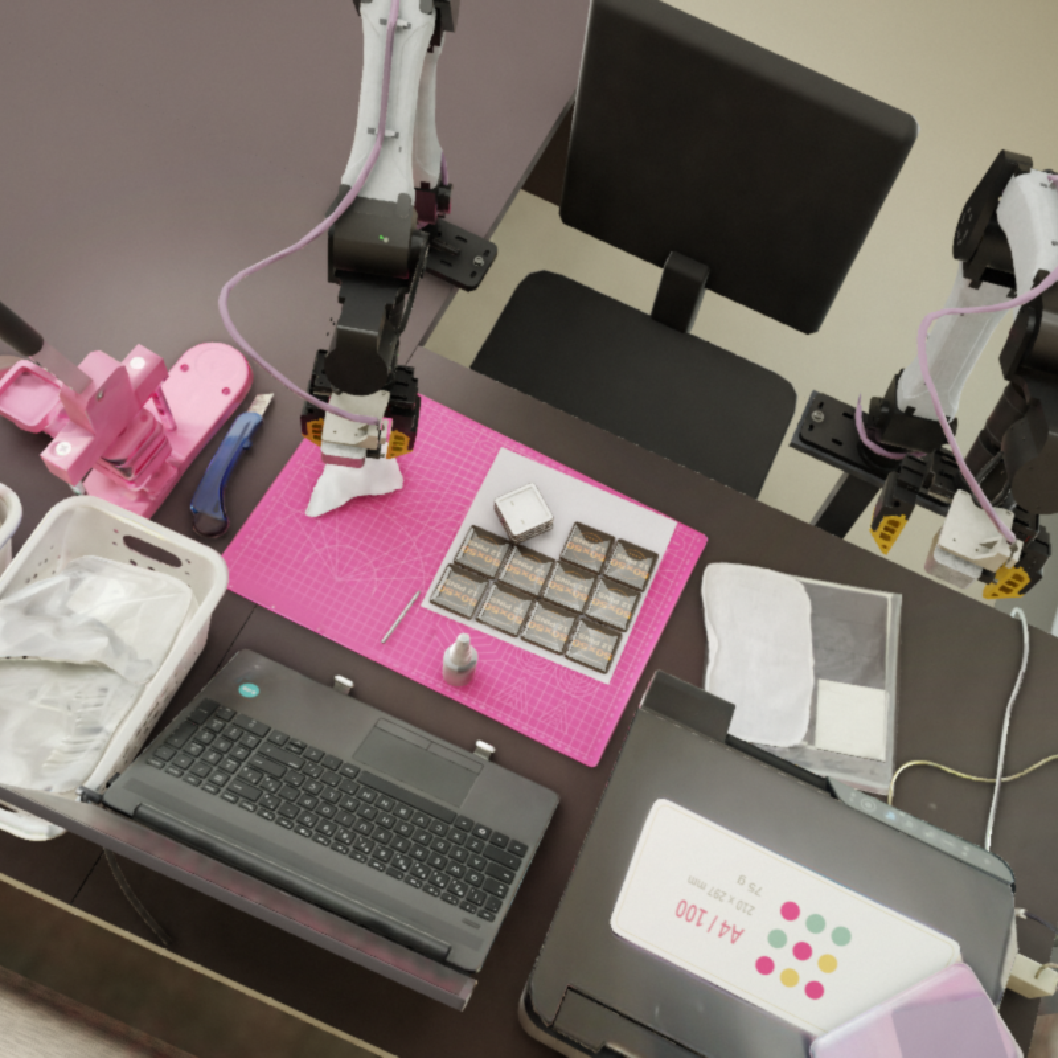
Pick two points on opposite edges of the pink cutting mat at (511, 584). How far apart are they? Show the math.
Real size: about 45.2 cm
Edge pixels: (281, 470), (651, 653)
Apparent size = sqrt((651 - 281)^2 + (653 - 470)^2) = 413 px
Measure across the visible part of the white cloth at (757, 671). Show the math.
Real size: about 20.3 cm
Edge pixels: (755, 567), (759, 744)
Apparent size = sqrt((759 - 755)^2 + (744 - 567)^2) = 177 px
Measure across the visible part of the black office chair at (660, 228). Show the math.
Real size: about 40.5 cm
Edge pixels: (562, 185), (831, 304)
Apparent size = sqrt((831 - 562)^2 + (304 - 185)^2) = 294 px
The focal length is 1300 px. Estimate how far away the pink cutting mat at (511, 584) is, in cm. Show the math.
Depth = focal length * real size / apparent size = 1300 * 45.2 / 413 = 142.3 cm
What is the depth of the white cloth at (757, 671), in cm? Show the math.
Depth = focal length * real size / apparent size = 1300 * 20.3 / 177 = 149.1 cm
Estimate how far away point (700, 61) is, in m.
1.498
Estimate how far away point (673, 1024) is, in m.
1.090
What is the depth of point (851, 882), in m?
1.164
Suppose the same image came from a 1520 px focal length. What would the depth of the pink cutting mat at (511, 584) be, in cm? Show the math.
Depth = focal length * real size / apparent size = 1520 * 45.2 / 413 = 166.4 cm
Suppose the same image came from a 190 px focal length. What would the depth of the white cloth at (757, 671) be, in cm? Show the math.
Depth = focal length * real size / apparent size = 190 * 20.3 / 177 = 21.8 cm
